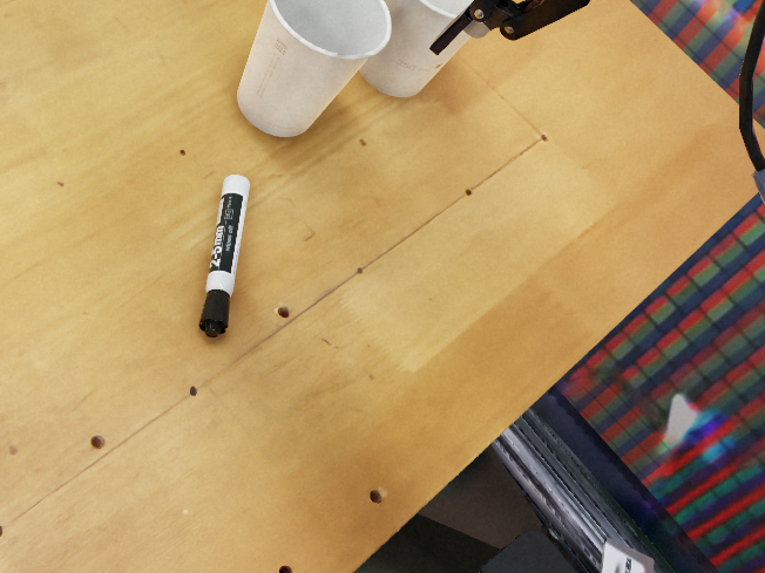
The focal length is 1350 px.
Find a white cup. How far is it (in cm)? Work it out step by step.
Pixel: (345, 26)
Edges: (265, 10), (344, 85)
Apparent size = √((344 − 265)² + (85 − 10)²) = 109 px
True size ≈ 7.6 cm
Distance = focal length × true size / apparent size = 1350 × 7.6 / 109 = 94.1 cm
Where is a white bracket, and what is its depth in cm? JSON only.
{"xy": [613, 548], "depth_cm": 100.7}
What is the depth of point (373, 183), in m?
0.98
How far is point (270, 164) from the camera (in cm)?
95.2
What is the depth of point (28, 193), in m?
0.86
